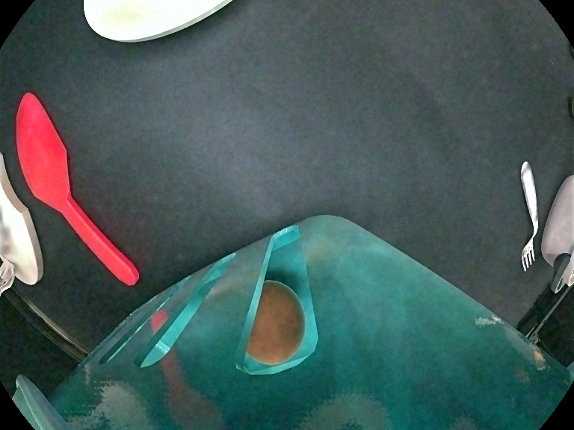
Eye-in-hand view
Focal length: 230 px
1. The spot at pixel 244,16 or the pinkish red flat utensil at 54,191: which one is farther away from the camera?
My answer is the pinkish red flat utensil at 54,191.
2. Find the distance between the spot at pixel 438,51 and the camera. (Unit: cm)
About 7.6 centimetres from the camera.
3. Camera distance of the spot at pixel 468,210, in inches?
4.5 inches.
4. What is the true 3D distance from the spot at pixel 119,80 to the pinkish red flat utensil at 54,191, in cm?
Roughly 8.5 centimetres.
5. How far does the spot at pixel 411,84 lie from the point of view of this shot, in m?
The depth is 0.084 metres.
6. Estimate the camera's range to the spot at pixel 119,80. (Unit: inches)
Around 3.0 inches.
